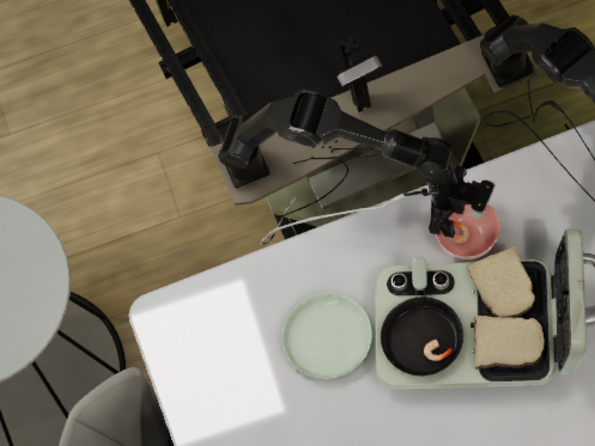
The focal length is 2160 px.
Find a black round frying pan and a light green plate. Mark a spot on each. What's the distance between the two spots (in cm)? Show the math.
Black round frying pan: pixel (425, 317), depth ≈ 429.8 cm
Light green plate: pixel (316, 327), depth ≈ 436.8 cm
Gap across the image ≈ 21.7 cm
Depth gap = 436.8 - 429.8 = 7.0 cm
Straight-line distance = √(gap across the image² + depth gap²) = √(21.7² + 7.0²) = 22.8 cm
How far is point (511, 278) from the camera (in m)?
4.285
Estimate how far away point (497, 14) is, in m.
4.619
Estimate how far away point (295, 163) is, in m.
4.517
